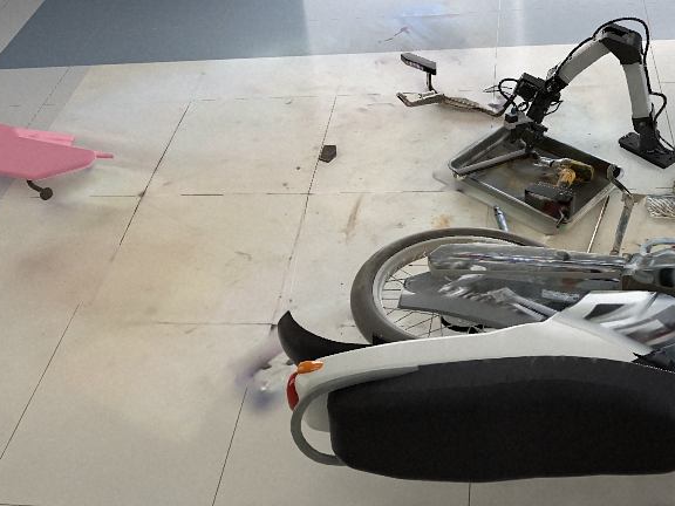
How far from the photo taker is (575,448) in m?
1.709

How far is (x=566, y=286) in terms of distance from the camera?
2.033 meters

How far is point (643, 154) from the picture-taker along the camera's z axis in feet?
9.203

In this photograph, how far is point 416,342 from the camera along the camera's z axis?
183.9 cm

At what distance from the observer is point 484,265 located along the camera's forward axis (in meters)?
2.095

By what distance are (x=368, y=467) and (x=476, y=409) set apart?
0.265 metres

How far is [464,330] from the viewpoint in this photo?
212.9 centimetres

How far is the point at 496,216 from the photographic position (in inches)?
105.67

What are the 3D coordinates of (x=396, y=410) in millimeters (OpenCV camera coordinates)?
(113, 300, 1684)

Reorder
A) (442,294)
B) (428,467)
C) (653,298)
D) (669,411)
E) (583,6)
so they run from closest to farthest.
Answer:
1. (669,411)
2. (428,467)
3. (653,298)
4. (442,294)
5. (583,6)

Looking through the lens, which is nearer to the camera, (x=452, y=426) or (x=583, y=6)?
(x=452, y=426)

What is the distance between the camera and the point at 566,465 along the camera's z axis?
68.37 inches

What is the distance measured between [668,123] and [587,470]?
1.607 metres

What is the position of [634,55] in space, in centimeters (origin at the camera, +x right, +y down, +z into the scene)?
(87.3, -58.0, 257.8)

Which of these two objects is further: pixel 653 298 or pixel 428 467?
pixel 653 298

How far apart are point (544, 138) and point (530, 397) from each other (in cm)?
137.1

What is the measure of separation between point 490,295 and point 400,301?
0.687 feet
